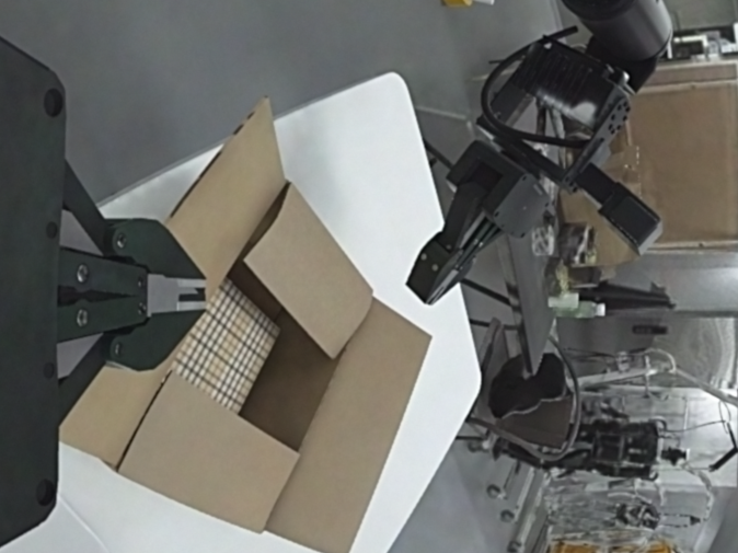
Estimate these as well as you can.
estimated depth of the point at (x=78, y=350): 9.9 cm
point-to-point distance the point at (x=230, y=459)–the point at (x=385, y=171): 42.1 cm
the point at (x=371, y=340) z-depth: 39.4 cm
camera range to the point at (x=413, y=199): 65.7 cm
camera range to the point at (x=529, y=115): 130.6 cm
